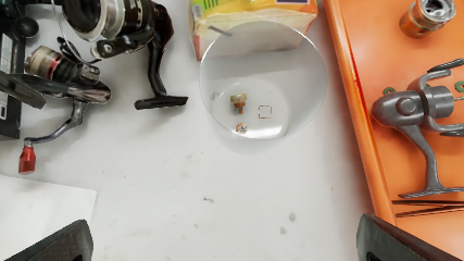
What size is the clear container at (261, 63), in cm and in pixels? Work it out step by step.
Physical size ≈ 8.7 cm
Edge pixels: (207, 121), (312, 43)
Size in the image = √((312 - 207)² + (121 - 43)²) = 131 px
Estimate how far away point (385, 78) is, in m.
0.262
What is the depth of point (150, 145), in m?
0.263
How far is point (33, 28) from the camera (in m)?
0.283
